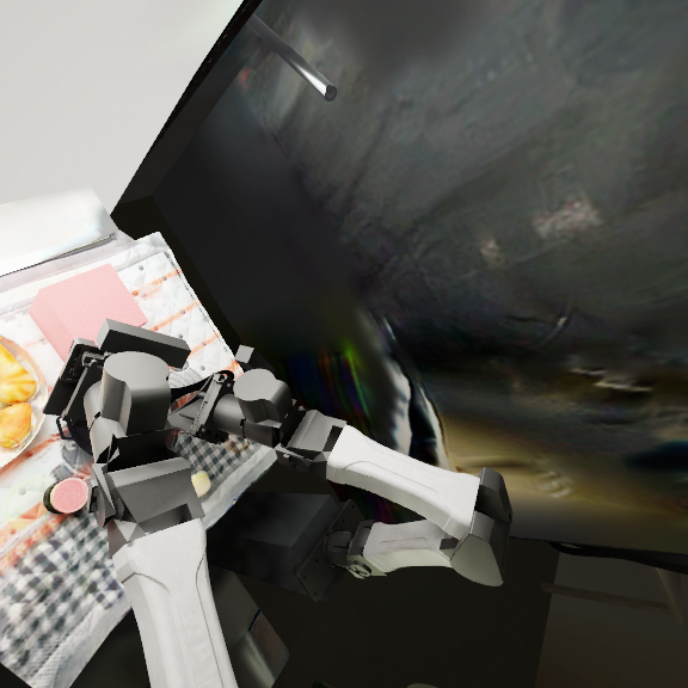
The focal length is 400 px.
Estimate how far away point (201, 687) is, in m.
0.284
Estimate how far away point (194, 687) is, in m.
0.281
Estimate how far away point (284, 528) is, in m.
0.841
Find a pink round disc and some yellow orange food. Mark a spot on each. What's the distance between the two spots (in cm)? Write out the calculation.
Pink round disc: pixel (67, 503), depth ≈ 53.4 cm
Yellow orange food: pixel (16, 385), depth ≈ 52.7 cm
Difference in the image plane ≈ 17.0 cm
Depth difference = 53.4 − 52.7 = 0.7 cm
Straight-line distance = √(difference in the image plane² + depth difference²) = √(17.0² + 0.7²) = 17.0 cm
